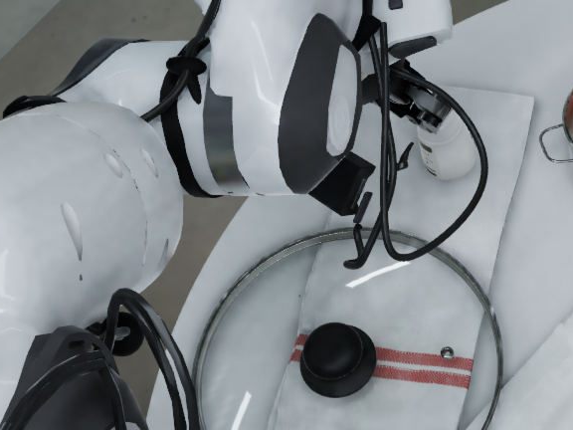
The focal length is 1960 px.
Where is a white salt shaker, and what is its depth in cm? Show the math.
Location: (446, 155)
Edge pixels: (421, 155), (474, 144)
Size in the image = √((474 - 421)² + (155 - 144)²) = 54 px
Physical size ≈ 4.3 cm
Distance = focal length · physical size / size in the image = 1960 · 4.3 / 54 = 156.1 cm
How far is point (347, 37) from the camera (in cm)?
125.0
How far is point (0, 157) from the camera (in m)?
0.909
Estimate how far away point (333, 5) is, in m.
1.210
